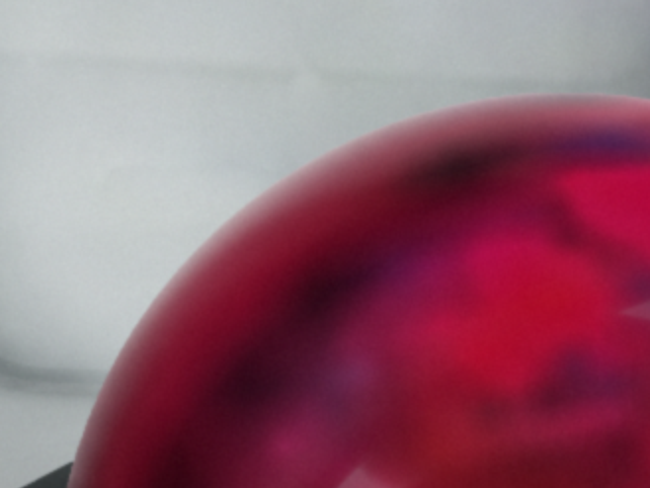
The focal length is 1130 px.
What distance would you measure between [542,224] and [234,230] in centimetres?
2.6

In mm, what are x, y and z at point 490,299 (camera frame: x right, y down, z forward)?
(10, 3, 68)

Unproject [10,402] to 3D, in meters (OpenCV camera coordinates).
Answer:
(-0.070, 0.035, 0.256)

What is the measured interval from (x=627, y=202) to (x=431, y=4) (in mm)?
200

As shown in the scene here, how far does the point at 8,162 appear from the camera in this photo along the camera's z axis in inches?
10.54

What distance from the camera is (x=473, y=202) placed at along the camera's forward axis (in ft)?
0.238

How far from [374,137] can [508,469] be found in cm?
3.2

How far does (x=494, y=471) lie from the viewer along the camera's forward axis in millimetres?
66

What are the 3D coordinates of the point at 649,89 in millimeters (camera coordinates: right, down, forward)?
(76, -36, 264)

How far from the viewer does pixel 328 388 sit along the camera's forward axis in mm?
68

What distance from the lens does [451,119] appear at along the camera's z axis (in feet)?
0.277

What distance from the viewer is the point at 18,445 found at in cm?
22.2

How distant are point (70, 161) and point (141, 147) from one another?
0.017m

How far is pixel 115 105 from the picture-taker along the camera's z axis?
10.49 inches

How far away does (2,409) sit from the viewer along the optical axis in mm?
249

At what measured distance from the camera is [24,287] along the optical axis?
270 millimetres

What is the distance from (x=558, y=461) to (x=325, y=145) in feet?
0.671
